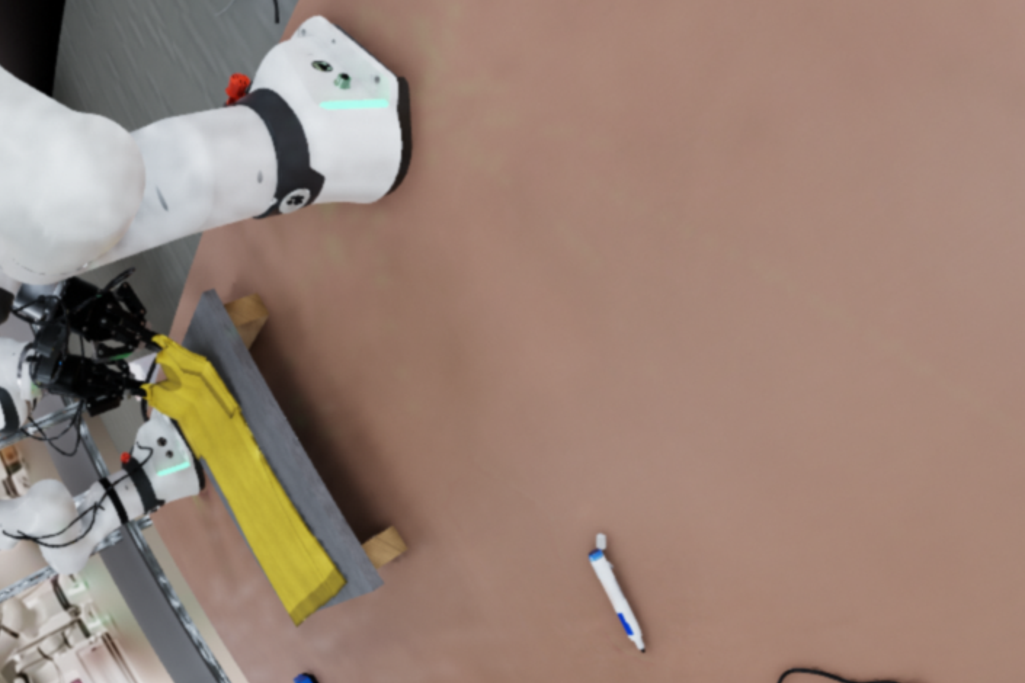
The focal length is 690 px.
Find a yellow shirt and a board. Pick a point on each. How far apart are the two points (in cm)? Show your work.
Yellow shirt: at (185, 388), depth ≈ 106.5 cm
Board: at (236, 323), depth ≈ 96.8 cm
Gap across the image ≈ 15.0 cm
Depth gap = 106.5 − 96.8 = 9.7 cm
Total distance = √(gap across the image² + depth gap²) = √(15.0² + 9.7²) = 17.9 cm
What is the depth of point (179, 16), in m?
2.230
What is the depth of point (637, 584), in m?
0.686
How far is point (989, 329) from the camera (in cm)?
36.4
